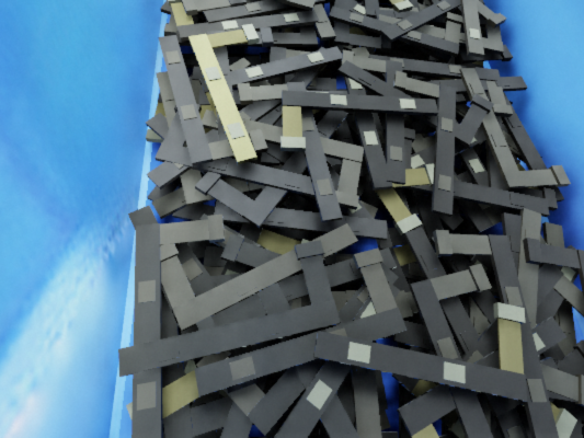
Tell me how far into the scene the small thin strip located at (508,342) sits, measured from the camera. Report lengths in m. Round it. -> 0.07 m
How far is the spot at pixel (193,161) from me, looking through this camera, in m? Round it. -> 0.08 m
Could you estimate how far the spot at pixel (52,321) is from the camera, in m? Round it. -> 0.06 m
